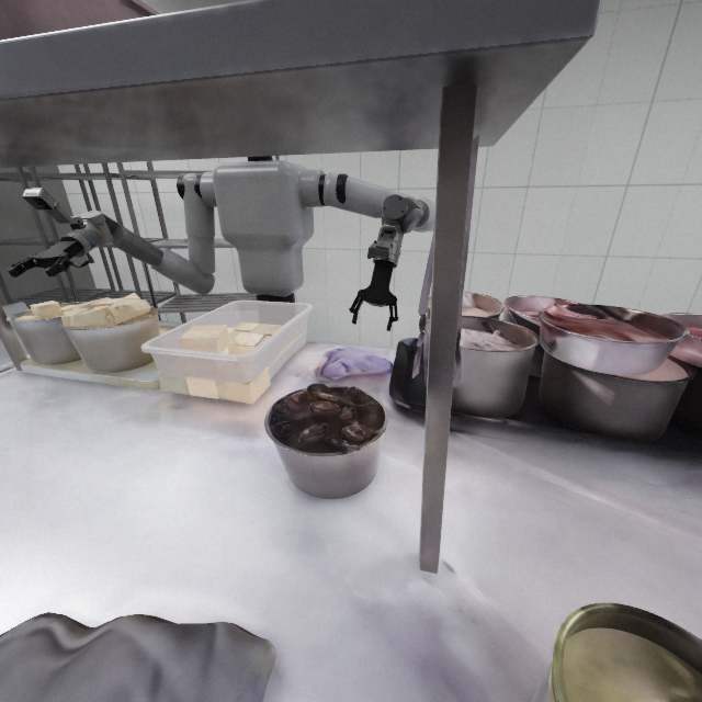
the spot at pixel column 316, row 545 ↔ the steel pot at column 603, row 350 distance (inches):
18.7
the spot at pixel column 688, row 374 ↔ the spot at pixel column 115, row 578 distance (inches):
32.6
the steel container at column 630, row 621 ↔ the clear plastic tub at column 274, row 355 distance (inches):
25.7
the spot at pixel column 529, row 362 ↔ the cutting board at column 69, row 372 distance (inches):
37.8
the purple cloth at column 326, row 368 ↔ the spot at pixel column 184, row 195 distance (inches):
29.0
